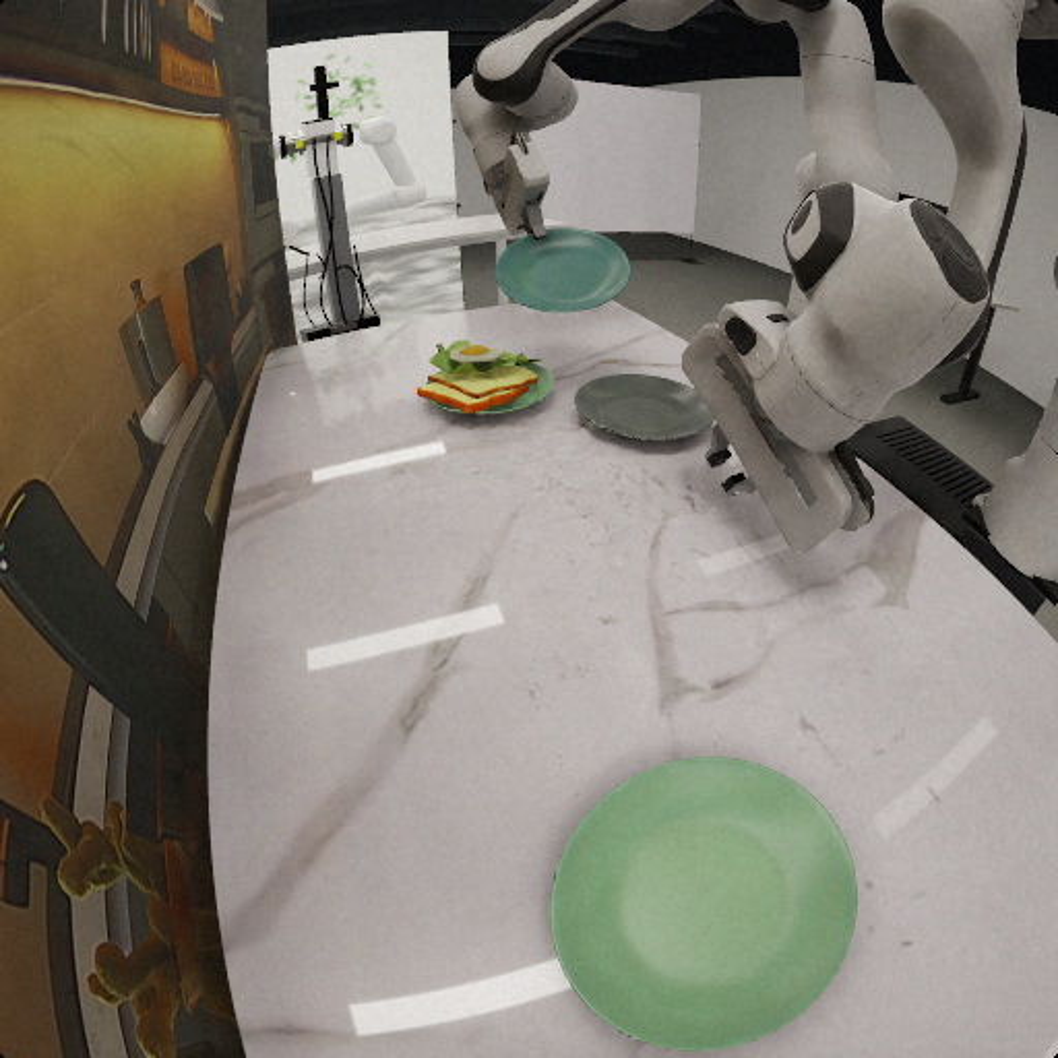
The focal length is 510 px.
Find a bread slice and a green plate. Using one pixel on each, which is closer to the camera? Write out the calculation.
Bread slice: pixel (499, 381), depth ≈ 65.5 cm
Green plate: pixel (691, 901), depth ≈ 22.6 cm
Comparison: 22.6 < 65.5
Answer: green plate
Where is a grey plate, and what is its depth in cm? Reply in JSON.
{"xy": [647, 395], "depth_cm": 67.7}
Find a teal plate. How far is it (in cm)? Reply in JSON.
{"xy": [573, 269], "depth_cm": 63.3}
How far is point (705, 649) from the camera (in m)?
0.369
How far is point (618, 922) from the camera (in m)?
0.220
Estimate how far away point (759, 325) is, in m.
0.320
